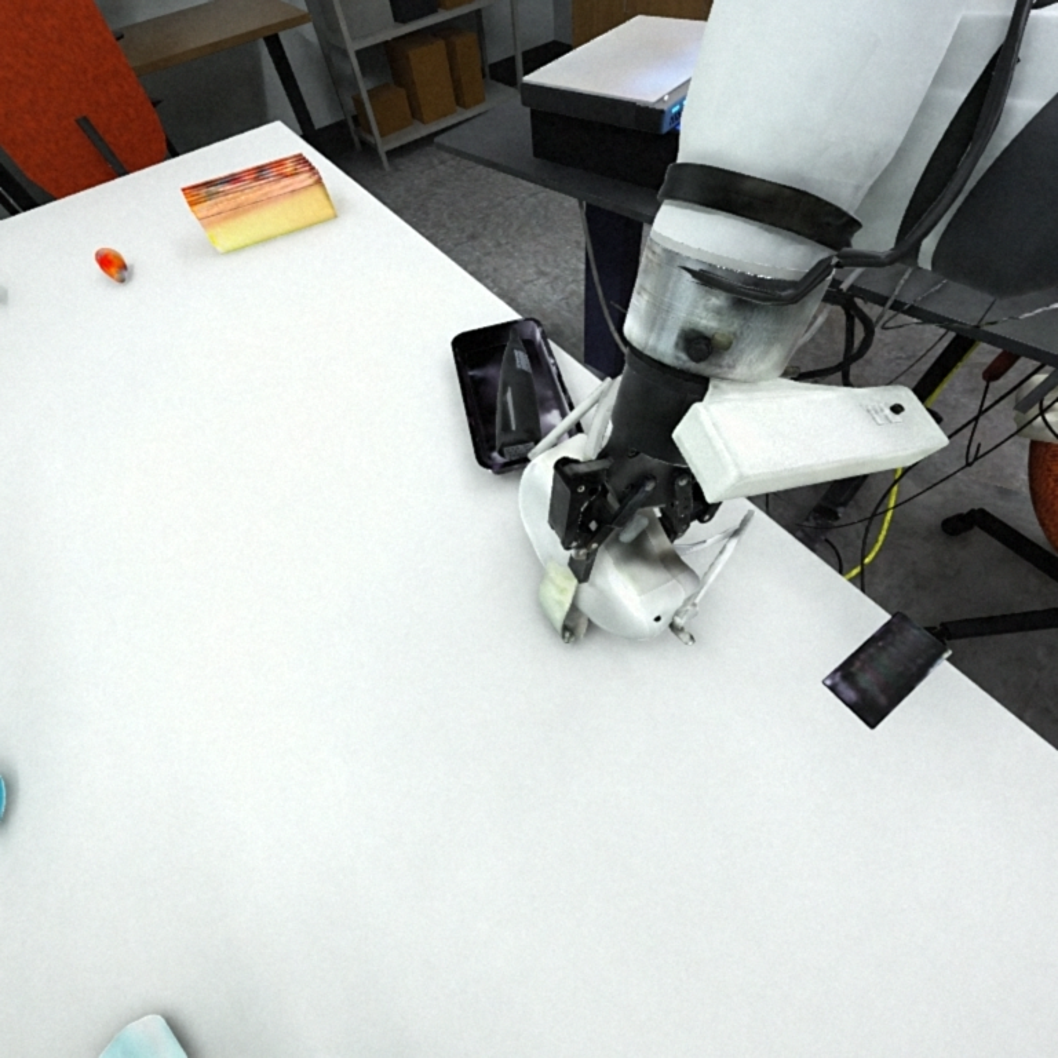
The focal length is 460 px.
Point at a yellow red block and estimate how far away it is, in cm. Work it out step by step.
Location: (306, 210)
Edge pixels: (209, 237), (331, 199)
Size in the image = √((331 − 209)² + (237 − 199)²) = 128 px
True size ≈ 21.7 cm
Distance = focal length × true size / size in the image = 460 × 21.7 / 128 = 78.0 cm
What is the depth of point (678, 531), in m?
0.348
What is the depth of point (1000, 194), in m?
0.183
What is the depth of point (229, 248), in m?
0.822
